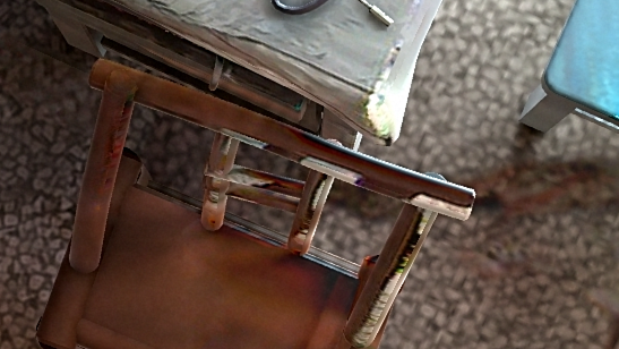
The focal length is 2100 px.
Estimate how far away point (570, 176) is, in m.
2.853
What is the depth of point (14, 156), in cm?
290.0
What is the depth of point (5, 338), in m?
2.873
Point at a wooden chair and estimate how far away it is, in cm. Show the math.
Position in the image: (286, 328)
Opposite edges: (75, 214), (386, 322)
Apparent span = √((386 - 75)² + (322 - 214)²) = 329 px
Physical span ≈ 37.2 cm
Distance from the camera = focal length · physical span / apparent span = 2100 · 37.2 / 329 = 237.4 cm
